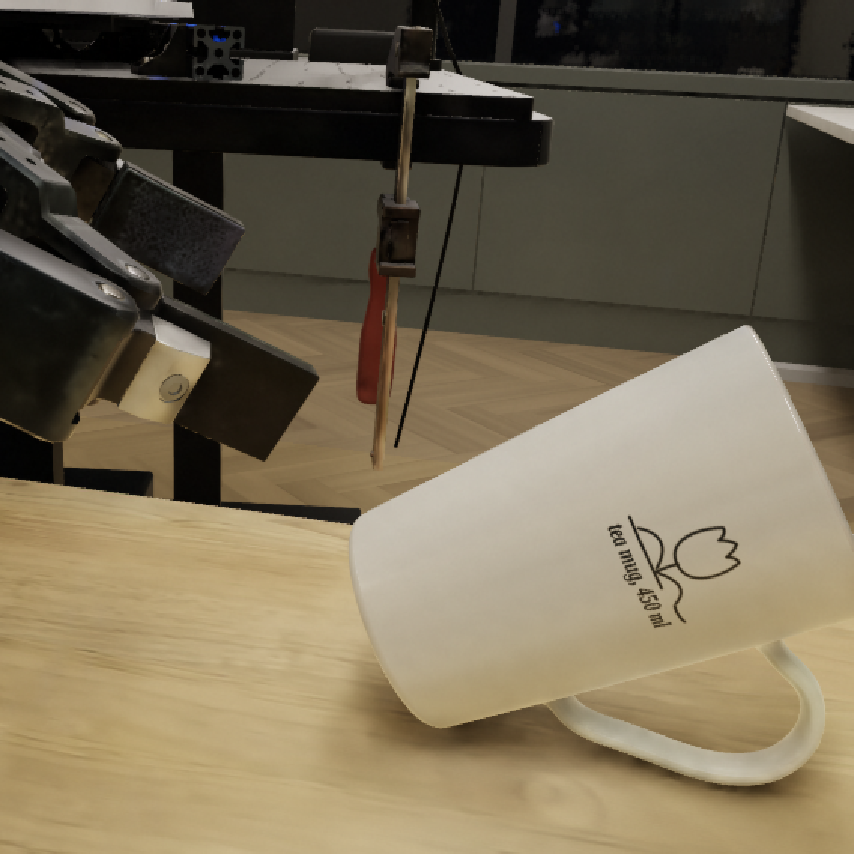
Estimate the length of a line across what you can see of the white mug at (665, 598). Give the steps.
True size ~ 12.7 cm
Endpoints: (419, 718), (843, 512)
Apparent size = sqrt((843 - 419)**2 + (718 - 512)**2) = 471 px
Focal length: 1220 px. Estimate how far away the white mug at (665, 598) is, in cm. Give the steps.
Distance from the camera = focal length * true size / apparent size = 1220 * 12.7 / 471 = 32.9 cm
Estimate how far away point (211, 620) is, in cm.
43.4
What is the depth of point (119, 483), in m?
1.313
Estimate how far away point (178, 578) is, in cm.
46.5
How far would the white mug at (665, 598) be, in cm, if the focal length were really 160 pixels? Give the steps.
Distance from the camera = focal length * true size / apparent size = 160 * 12.7 / 471 = 4.3 cm
